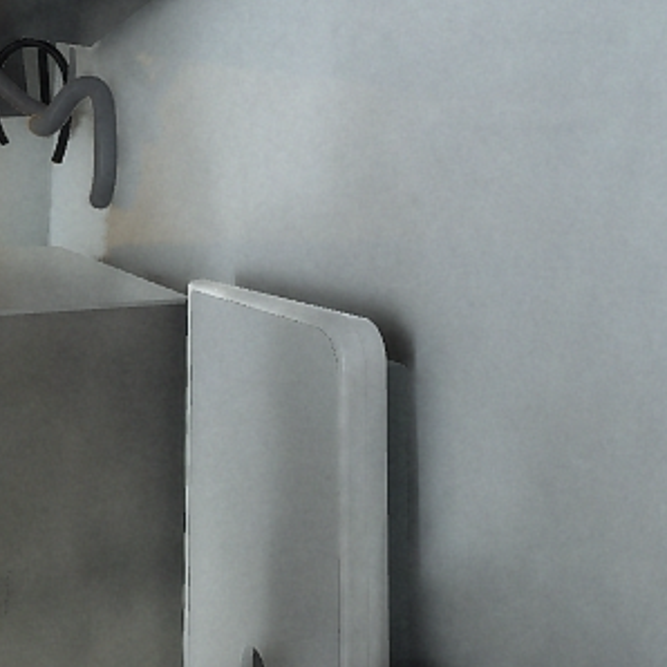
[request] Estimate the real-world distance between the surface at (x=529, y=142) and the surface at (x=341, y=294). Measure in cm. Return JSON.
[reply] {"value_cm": 7.2}
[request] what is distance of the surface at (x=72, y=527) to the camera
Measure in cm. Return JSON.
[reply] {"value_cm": 21.6}
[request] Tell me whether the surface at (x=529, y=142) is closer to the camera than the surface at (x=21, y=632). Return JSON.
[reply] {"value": true}
